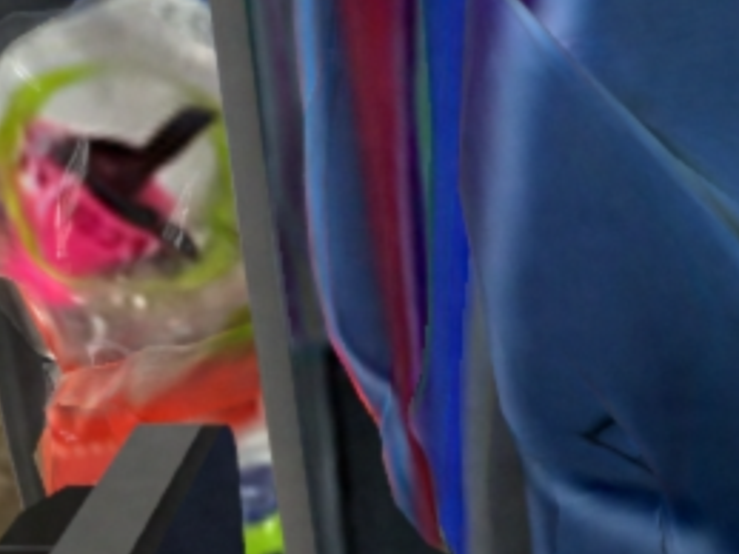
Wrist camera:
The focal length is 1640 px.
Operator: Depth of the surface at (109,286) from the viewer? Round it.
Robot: about 65 cm
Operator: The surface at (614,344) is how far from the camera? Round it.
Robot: about 18 cm
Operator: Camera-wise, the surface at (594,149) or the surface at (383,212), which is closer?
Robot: the surface at (594,149)
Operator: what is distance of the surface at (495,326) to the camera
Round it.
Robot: about 18 cm
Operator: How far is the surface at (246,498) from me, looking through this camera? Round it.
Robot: about 58 cm
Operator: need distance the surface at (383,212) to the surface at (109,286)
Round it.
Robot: about 36 cm
